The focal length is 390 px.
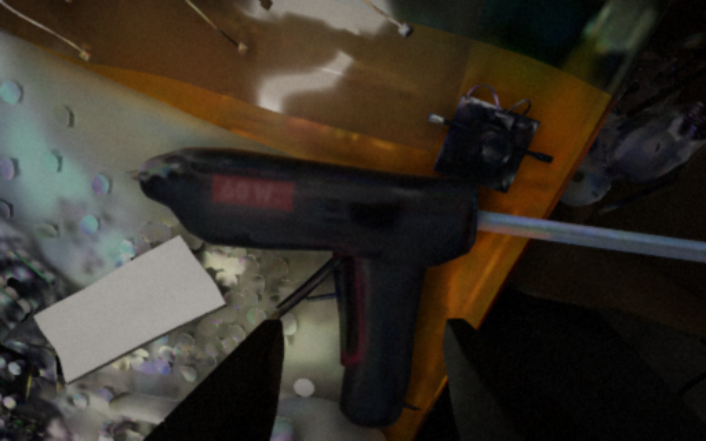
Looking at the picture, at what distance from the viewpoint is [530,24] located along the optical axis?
192 millimetres

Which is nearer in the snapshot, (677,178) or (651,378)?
(651,378)

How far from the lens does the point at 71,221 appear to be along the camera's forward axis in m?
0.255

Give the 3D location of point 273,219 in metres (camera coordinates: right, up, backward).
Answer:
(-0.039, 0.000, -0.195)

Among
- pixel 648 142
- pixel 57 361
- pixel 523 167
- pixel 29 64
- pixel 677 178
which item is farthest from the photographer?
pixel 648 142

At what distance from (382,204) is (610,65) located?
0.132 meters

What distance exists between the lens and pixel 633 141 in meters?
0.700

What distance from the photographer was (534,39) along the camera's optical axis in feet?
0.636

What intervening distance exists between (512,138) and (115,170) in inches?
9.04

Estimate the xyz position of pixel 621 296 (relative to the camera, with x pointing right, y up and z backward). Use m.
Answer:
(0.306, -0.087, -0.448)

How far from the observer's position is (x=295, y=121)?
220 mm

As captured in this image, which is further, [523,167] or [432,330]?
[432,330]

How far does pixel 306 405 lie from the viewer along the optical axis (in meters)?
0.256

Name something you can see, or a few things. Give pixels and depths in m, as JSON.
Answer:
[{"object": "white rectangular strip", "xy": [168, 290], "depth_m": 0.249}, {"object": "black square module", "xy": [491, 131], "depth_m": 0.189}]

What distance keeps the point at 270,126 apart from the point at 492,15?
12.8 cm

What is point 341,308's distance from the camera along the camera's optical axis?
0.724 feet

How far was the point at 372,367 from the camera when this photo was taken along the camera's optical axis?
220mm

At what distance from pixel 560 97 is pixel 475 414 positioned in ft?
0.586
